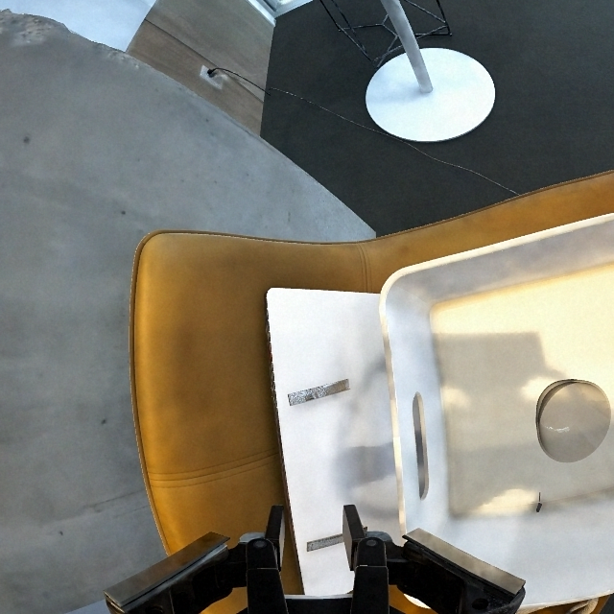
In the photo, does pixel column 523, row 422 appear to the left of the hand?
no
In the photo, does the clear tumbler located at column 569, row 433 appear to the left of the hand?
no
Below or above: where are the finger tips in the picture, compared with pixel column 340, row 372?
below
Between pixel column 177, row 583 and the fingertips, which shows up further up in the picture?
the fingertips
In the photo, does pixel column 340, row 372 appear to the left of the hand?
no
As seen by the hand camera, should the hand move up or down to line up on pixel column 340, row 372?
up
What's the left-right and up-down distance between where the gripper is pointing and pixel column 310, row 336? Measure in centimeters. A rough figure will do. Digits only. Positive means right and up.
(0, 11)
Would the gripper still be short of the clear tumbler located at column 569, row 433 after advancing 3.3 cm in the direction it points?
yes
